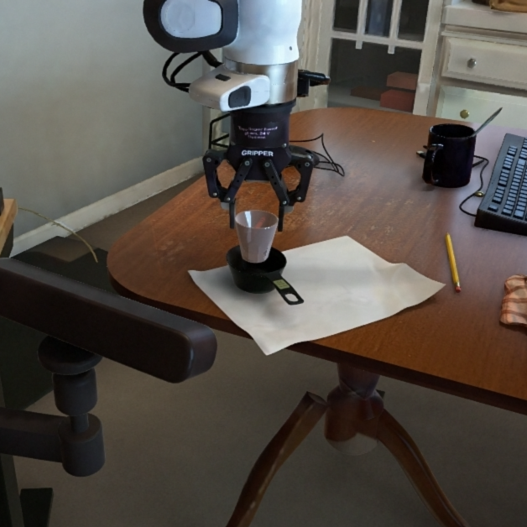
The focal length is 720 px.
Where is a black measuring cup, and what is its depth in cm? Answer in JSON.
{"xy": [241, 276], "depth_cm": 96.3}
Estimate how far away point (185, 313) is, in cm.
95.4
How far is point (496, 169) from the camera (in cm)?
131.5
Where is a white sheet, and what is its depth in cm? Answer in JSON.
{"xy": [342, 270], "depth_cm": 103.6}
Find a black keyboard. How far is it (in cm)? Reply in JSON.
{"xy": [519, 171], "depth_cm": 131.2}
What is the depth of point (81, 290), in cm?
43.7
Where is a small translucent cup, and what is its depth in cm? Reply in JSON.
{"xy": [259, 224], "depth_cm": 98.4}
